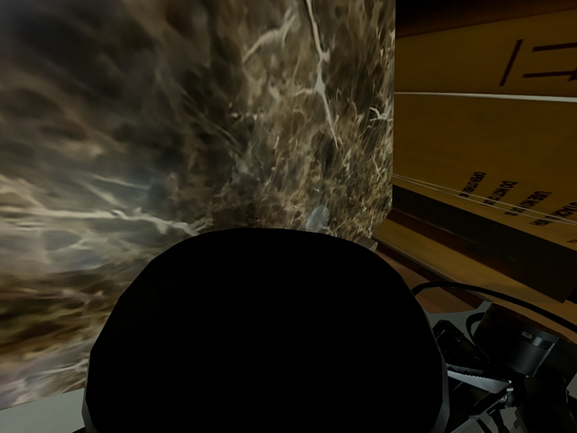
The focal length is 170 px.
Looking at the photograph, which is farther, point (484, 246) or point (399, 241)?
point (399, 241)

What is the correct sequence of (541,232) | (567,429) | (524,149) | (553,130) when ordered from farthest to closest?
(541,232) → (524,149) → (553,130) → (567,429)

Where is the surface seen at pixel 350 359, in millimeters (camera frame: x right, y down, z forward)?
(8, 18, 22)

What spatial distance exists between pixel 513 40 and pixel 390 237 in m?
1.521

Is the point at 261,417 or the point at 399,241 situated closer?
the point at 261,417

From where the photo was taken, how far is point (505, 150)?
1.614ft

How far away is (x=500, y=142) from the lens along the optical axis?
19.16 inches

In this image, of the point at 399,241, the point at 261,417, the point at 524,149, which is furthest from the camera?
the point at 399,241

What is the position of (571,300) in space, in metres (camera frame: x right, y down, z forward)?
(1.358, 0.404, 0.827)

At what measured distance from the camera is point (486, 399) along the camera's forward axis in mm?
183

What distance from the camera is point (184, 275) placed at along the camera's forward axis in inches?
1.10

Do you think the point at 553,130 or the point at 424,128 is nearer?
the point at 553,130

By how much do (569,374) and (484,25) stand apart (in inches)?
23.09

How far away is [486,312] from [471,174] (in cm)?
59.9

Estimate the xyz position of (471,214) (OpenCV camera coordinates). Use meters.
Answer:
(1.171, -0.013, 1.105)

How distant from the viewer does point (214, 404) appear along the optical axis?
1.8 cm

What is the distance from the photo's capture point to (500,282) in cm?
106.8

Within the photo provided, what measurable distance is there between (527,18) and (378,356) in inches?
24.90

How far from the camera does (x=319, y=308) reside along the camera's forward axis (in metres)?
0.026

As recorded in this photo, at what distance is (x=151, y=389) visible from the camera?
0.019 m

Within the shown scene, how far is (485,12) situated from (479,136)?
28.7 centimetres

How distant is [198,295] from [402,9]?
800 millimetres

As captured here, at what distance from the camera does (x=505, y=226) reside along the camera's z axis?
3.309 feet
